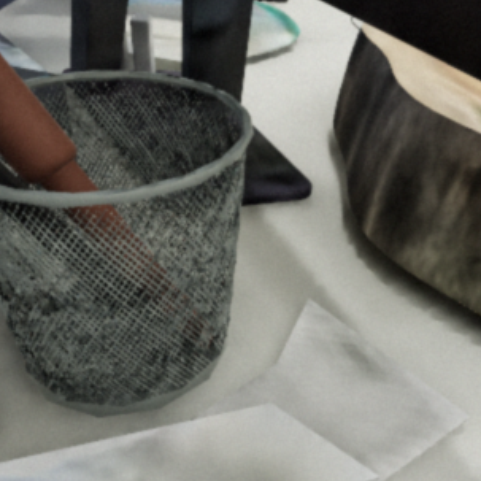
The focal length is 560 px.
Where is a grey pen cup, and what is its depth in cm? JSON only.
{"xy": [57, 343], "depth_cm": 15.5}
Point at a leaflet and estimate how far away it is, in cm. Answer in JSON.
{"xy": [319, 394], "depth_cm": 18.3}
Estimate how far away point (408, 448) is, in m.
0.17
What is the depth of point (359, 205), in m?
0.26
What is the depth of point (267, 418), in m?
0.17
